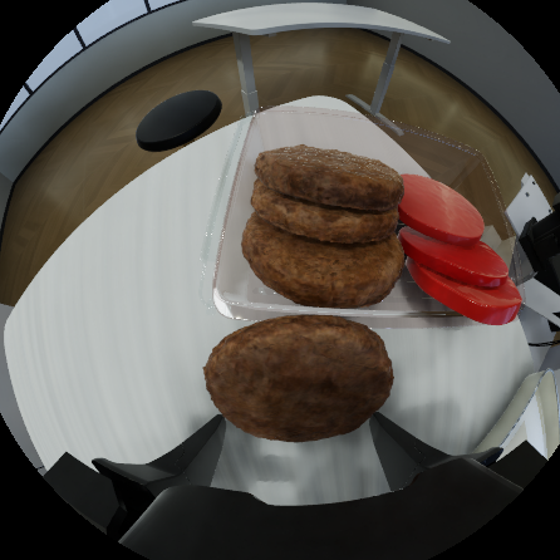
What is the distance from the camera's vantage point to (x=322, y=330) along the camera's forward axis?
8.0 centimetres

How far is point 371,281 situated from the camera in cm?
8.7

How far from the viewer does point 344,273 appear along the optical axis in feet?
0.29

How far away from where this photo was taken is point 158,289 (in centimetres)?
14.7

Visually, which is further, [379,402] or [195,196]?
[195,196]

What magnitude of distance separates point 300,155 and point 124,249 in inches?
6.18

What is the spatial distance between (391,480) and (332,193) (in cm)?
14.6

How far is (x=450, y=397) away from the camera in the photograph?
117 mm

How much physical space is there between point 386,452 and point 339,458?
4.7cm

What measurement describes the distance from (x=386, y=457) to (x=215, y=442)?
0.294ft

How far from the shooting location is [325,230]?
9.5 centimetres

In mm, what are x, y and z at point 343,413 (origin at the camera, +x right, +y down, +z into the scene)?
(31, 67, 94)

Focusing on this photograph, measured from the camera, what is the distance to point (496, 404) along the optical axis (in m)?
0.11

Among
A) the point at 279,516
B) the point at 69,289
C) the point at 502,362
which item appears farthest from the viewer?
the point at 69,289

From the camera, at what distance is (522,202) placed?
193 mm

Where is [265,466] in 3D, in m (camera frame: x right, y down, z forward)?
(-0.011, 0.128, 0.115)

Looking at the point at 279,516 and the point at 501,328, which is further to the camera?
the point at 501,328
